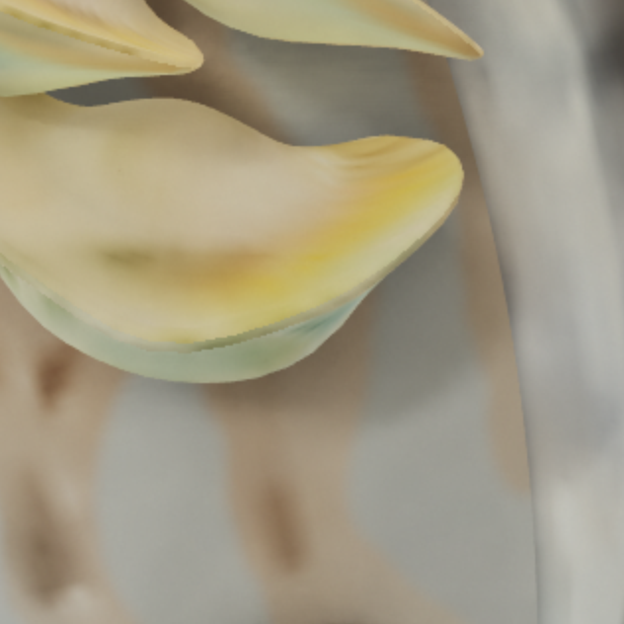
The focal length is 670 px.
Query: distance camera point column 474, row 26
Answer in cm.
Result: 8.1
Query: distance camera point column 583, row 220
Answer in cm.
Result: 7.9
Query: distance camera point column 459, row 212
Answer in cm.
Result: 9.0
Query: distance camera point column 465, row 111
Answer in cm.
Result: 8.7
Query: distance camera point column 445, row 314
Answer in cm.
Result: 9.2
